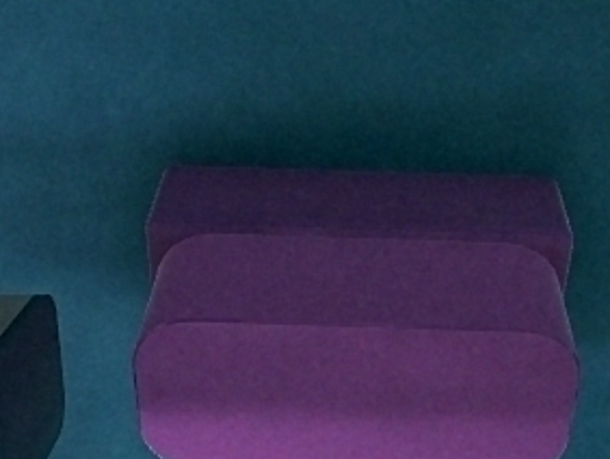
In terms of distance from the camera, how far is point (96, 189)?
0.173 m

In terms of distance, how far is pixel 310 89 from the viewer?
16.1 centimetres

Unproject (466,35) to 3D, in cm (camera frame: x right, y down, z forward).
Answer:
(2.4, -2.9, 15.4)

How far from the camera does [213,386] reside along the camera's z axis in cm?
14.4

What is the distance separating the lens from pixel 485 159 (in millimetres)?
166

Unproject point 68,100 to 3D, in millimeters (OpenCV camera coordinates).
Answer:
(-37, -20, 164)

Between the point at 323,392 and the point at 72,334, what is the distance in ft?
0.214

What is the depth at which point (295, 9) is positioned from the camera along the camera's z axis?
154 millimetres

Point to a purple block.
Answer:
(338, 349)

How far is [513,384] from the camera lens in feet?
0.464

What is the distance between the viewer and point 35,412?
139mm

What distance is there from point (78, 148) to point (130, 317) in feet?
0.116

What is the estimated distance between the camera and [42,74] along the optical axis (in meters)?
0.162

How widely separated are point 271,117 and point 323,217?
0.064 ft
